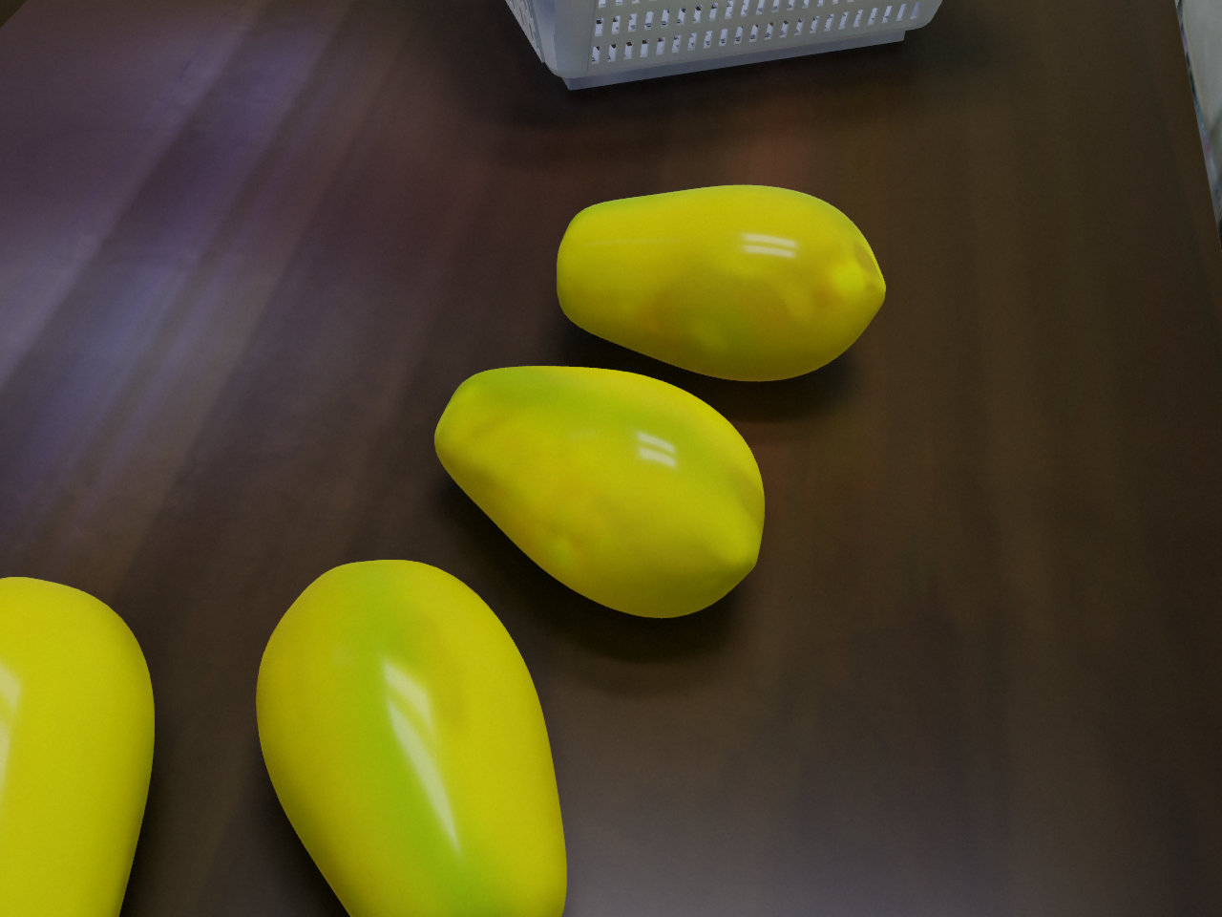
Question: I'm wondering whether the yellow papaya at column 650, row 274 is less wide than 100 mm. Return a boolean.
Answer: True

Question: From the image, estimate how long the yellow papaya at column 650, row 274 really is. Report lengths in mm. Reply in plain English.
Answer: 110 mm or so.

